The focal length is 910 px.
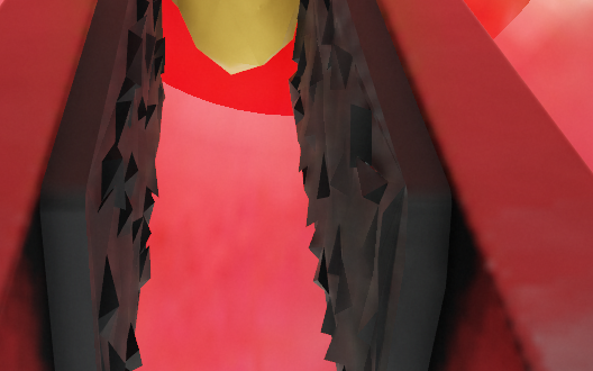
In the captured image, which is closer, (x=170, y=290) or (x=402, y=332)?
(x=402, y=332)

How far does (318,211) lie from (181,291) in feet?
0.171

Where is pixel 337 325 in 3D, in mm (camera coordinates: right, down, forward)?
(3, 9, 59)

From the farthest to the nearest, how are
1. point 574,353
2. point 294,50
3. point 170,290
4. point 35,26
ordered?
point 170,290, point 294,50, point 35,26, point 574,353

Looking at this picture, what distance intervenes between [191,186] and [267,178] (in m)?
0.010

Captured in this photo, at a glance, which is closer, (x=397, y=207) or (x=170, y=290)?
(x=397, y=207)

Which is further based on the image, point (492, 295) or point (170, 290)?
point (170, 290)

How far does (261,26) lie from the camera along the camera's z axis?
3.24 inches

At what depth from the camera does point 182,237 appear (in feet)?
0.397

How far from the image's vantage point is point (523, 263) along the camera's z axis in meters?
0.035

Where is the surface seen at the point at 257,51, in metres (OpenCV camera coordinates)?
(-0.004, -0.012, 0.083)

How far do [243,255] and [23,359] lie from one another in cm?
8.7

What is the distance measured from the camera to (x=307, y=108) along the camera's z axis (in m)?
0.080

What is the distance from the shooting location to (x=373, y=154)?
0.161 feet

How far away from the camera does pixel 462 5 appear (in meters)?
0.058

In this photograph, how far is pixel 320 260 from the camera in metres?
0.066

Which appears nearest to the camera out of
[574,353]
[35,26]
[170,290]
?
[574,353]

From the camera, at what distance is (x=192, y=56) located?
0.382 feet

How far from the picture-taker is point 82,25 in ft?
0.172

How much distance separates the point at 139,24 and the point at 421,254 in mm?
28

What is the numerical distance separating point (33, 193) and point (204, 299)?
83 mm

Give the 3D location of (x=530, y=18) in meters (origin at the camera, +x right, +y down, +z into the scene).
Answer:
(0.030, -0.021, 0.117)
